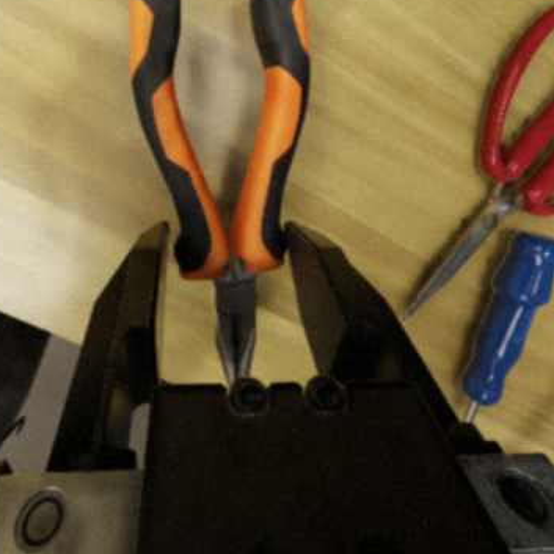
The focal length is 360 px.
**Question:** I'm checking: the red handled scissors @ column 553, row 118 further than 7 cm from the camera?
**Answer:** yes

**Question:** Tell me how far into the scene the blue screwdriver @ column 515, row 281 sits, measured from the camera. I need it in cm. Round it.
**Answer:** Depth: 20 cm.

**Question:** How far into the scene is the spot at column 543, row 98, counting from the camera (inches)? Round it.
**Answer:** Close to 7 in.

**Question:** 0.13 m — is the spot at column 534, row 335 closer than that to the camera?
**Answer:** no

